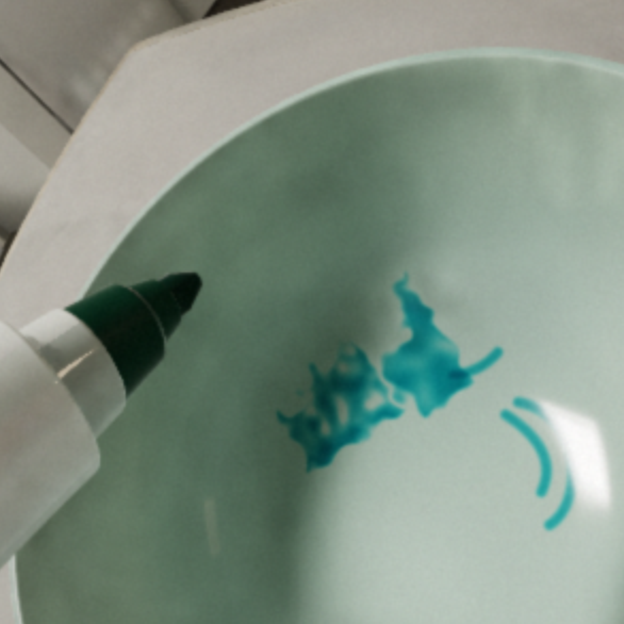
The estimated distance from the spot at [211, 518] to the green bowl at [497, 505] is 7 cm.
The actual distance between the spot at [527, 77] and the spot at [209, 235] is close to 8 cm.
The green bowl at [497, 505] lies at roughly 13 cm from the camera.
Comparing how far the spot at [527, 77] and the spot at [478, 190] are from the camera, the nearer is the spot at [527, 77].
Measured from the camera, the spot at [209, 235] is 14 cm away.
